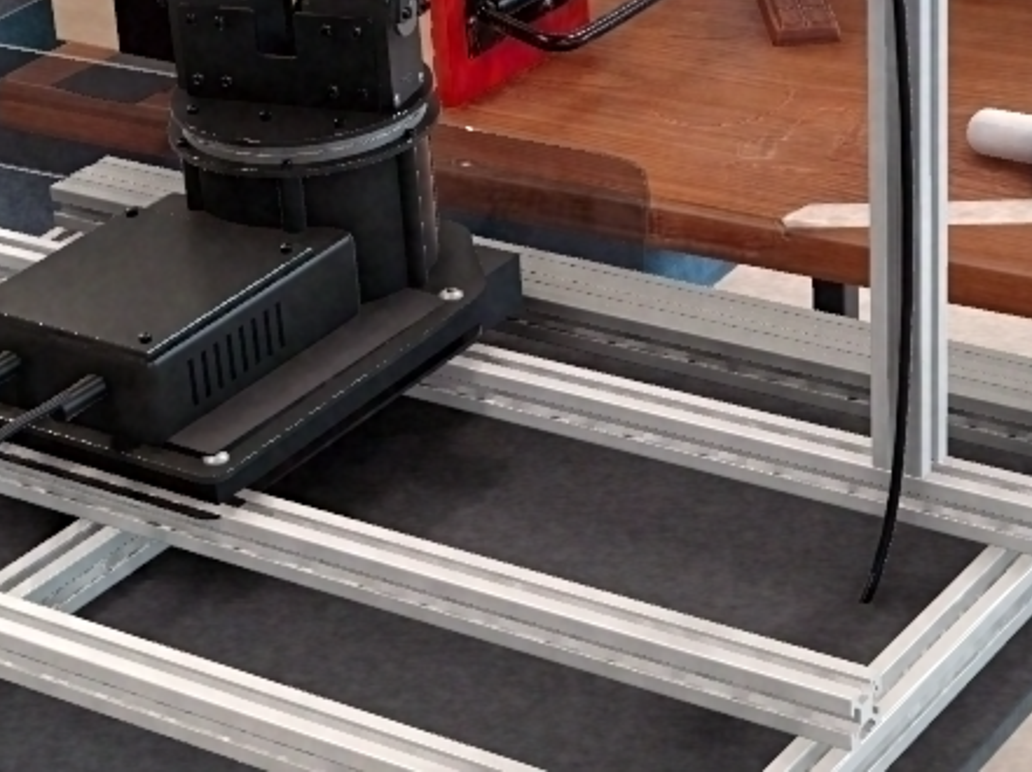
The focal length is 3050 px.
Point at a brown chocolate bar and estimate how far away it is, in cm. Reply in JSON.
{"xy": [785, 3], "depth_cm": 147.2}
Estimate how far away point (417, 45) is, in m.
1.135
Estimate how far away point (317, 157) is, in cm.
111.4
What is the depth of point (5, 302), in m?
1.082
